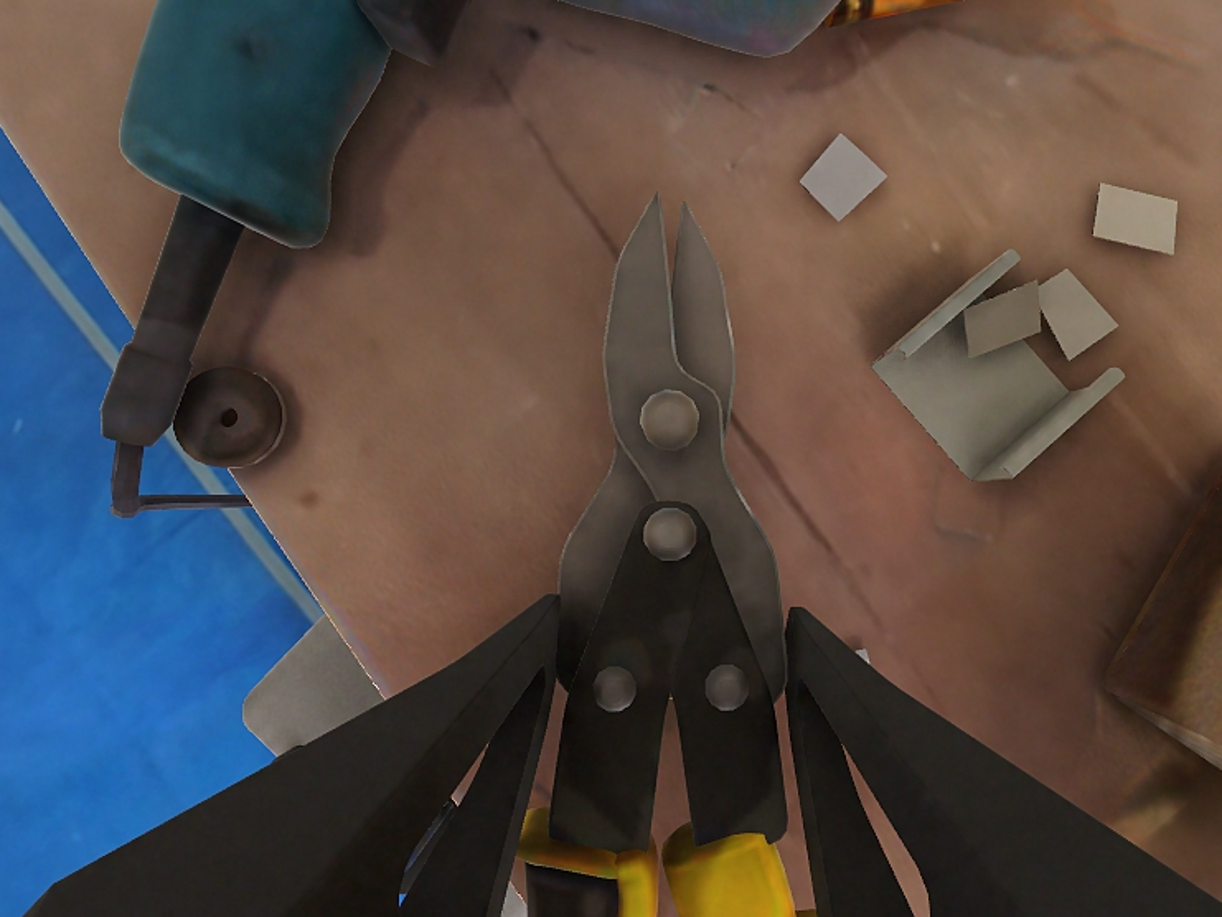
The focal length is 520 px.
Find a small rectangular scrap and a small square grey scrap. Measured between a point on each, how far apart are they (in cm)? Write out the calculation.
Small rectangular scrap: at (1153, 231), depth ≈ 16.7 cm
Small square grey scrap: at (840, 180), depth ≈ 16.4 cm
Offset across the image ≈ 10.3 cm
Depth offset = 16.7 - 16.4 = 0.3 cm
Total distance = √(offset across the image² + depth offset²) = √(10.3² + 0.3²) = 10.3 cm
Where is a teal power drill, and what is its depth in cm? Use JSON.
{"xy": [220, 106], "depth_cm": 12.9}
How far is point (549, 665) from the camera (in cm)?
10.3
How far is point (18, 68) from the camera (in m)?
0.163
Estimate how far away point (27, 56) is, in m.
0.163
